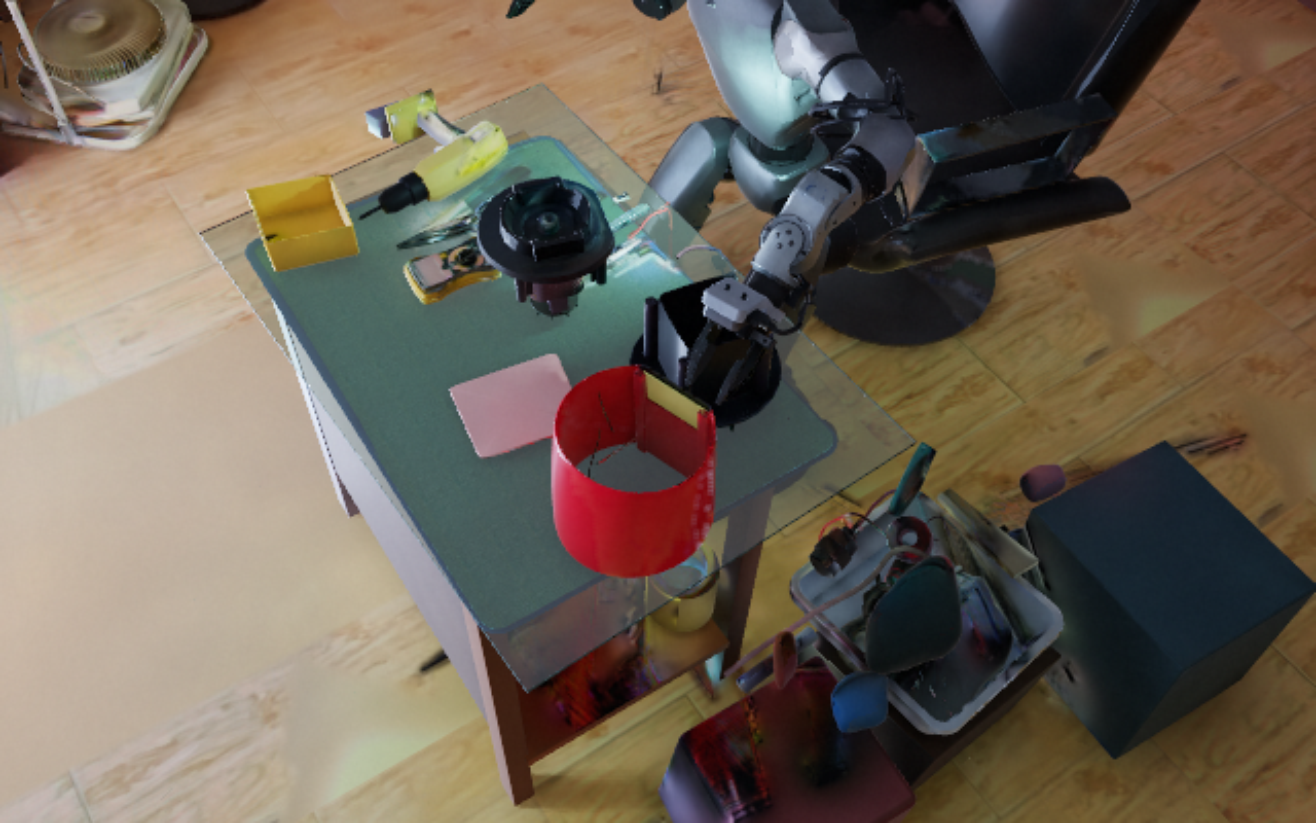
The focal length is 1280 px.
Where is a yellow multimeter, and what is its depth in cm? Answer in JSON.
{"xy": [455, 262], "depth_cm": 176.2}
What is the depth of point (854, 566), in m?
2.101
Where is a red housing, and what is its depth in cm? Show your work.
Pixel: (652, 410)
Edges: (634, 366), (634, 578)
Size in the image = 578 - 366 = 212 px
Actual size ≈ 24.4 cm
Depth = focal length × actual size / size in the image = 1280 × 24.4 / 212 = 147.3 cm
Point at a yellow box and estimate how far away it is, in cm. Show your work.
Pixel: (307, 227)
Edges: (259, 231), (347, 212)
Size in the image = √((347 - 259)² + (231 - 212)²) = 90 px
Actual size ≈ 12.9 cm
Depth = focal length × actual size / size in the image = 1280 × 12.9 / 90 = 183.5 cm
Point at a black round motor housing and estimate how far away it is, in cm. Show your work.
Pixel: (529, 231)
Edges: (511, 187), (583, 281)
Size in the image = √((583 - 511)² + (281 - 187)²) = 118 px
Actual size ≈ 15.3 cm
Depth = focal length × actual size / size in the image = 1280 × 15.3 / 118 = 166.0 cm
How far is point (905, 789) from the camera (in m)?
1.798
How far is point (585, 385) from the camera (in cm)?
147.4
